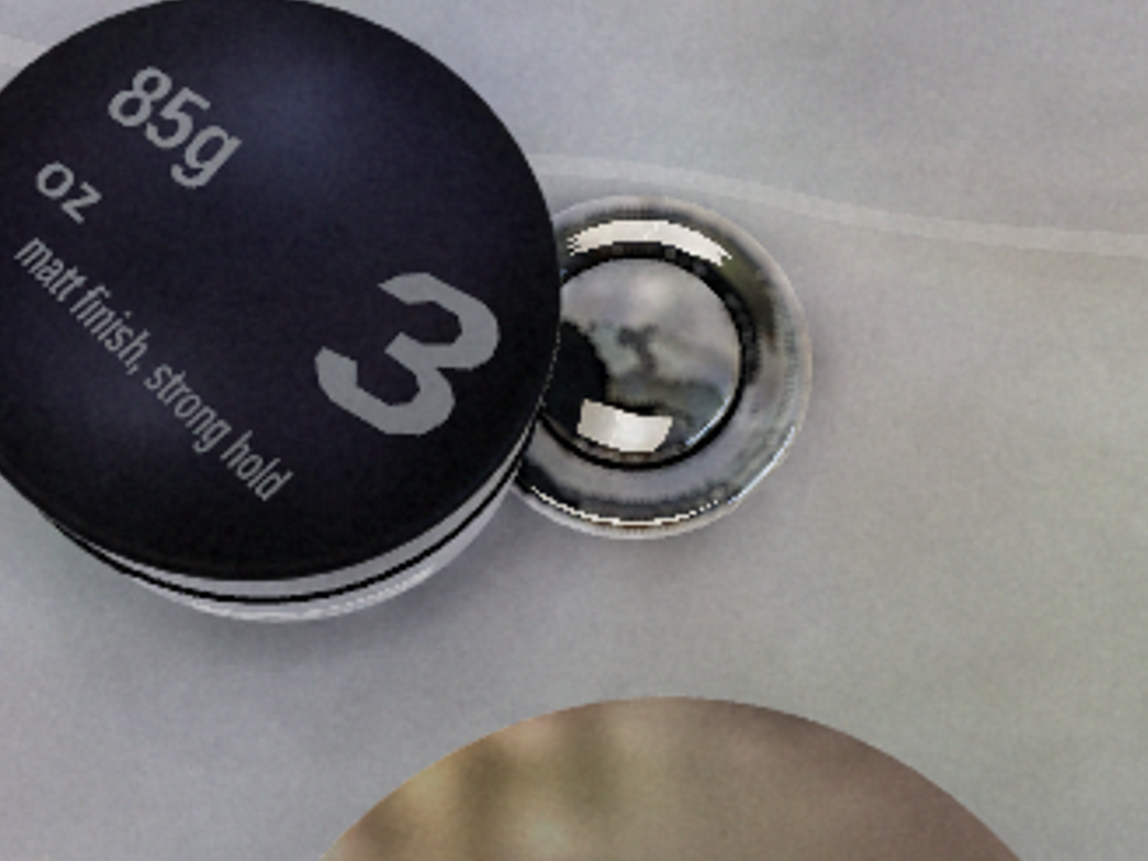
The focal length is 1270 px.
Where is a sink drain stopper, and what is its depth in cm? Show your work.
Location: (666, 351)
Opposite edges: (629, 461), (663, 263)
Span in pixels = sqrt((663 - 629)^2 + (461 - 263)^2) = 201 px
Actual span: about 3.2 cm
Depth = focal length * actual span / span in pixels = 1270 * 3.2 / 201 = 20.2 cm
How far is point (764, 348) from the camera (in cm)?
19.9
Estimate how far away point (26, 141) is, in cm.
14.4
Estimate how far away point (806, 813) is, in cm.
10.5
